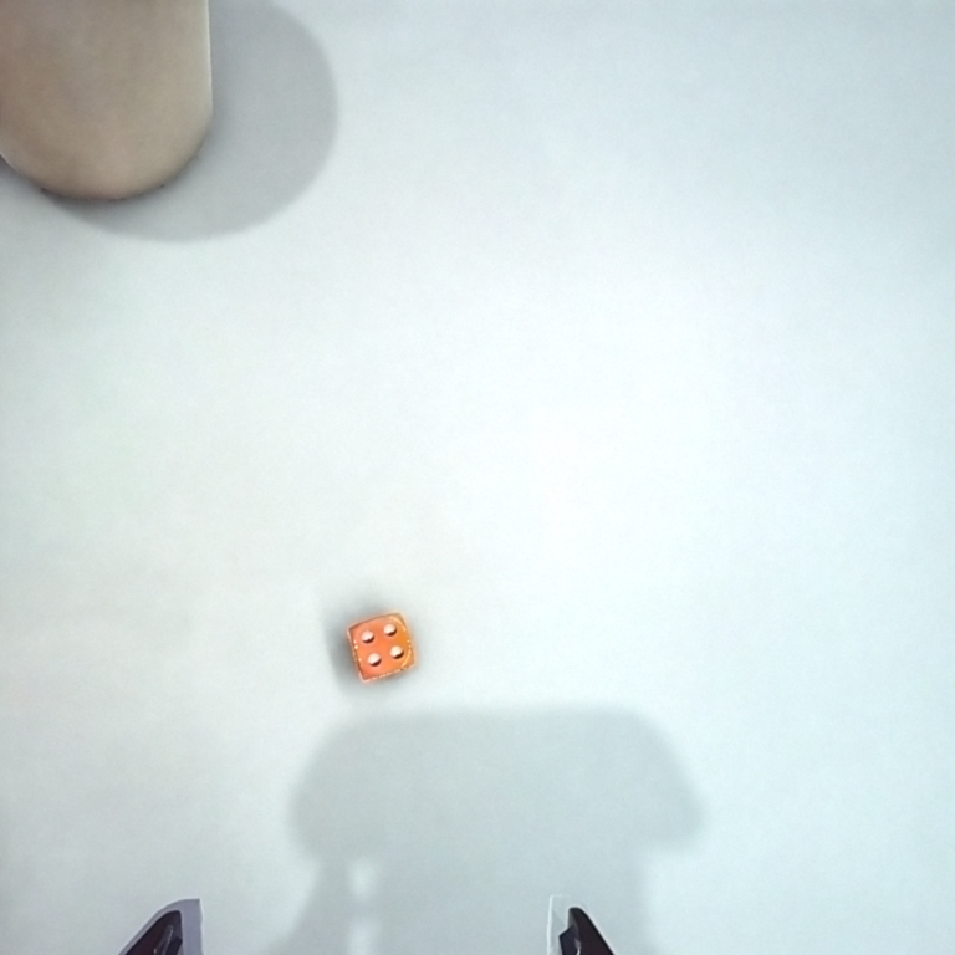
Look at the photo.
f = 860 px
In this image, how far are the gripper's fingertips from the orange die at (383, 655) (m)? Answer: 0.079
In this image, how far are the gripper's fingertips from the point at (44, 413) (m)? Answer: 0.142
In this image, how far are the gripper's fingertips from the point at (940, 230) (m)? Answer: 0.238
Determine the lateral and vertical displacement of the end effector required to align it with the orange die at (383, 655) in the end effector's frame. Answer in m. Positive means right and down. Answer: (-0.006, 0.013)
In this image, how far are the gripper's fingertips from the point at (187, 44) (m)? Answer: 0.168
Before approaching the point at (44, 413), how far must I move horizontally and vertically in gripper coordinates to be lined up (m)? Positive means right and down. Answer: (-0.082, -0.029)
